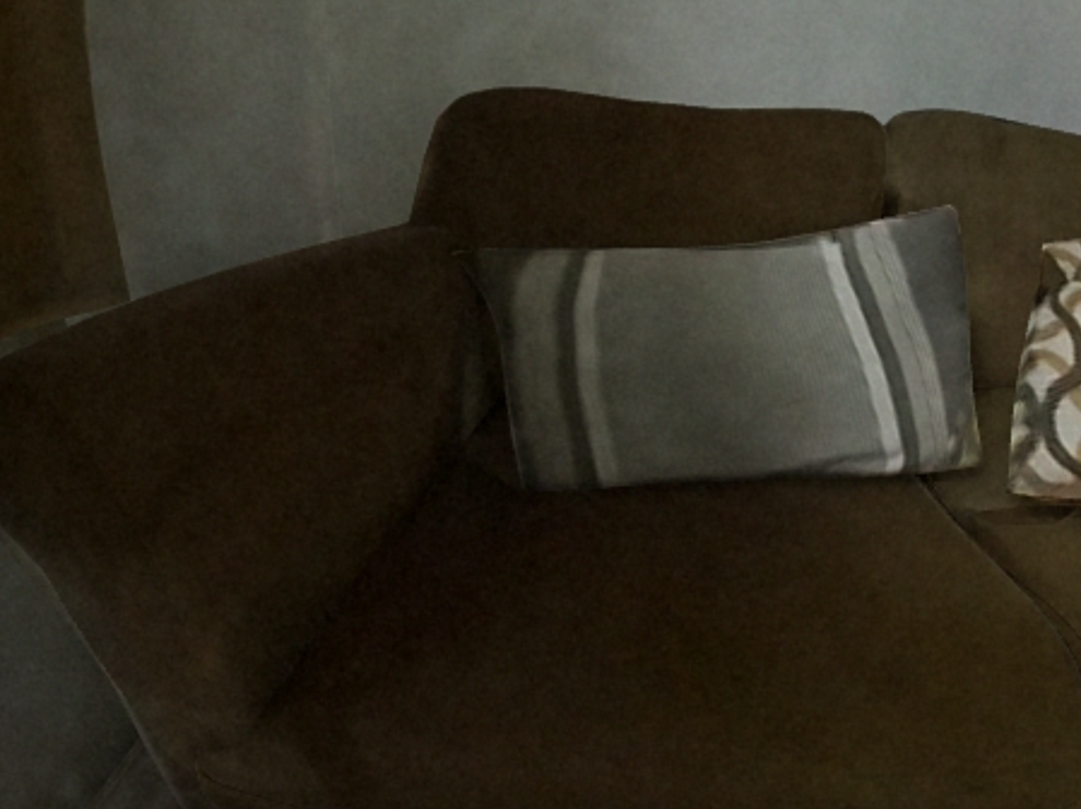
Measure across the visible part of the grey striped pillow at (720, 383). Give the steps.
Real span ≈ 28.2 cm
Edge pixels: (708, 245), (730, 481)
Apparent span = √((730 − 708)² + (481 − 245)²) = 237 px
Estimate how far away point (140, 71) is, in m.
0.737
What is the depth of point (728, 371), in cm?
74.7
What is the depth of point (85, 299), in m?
0.475
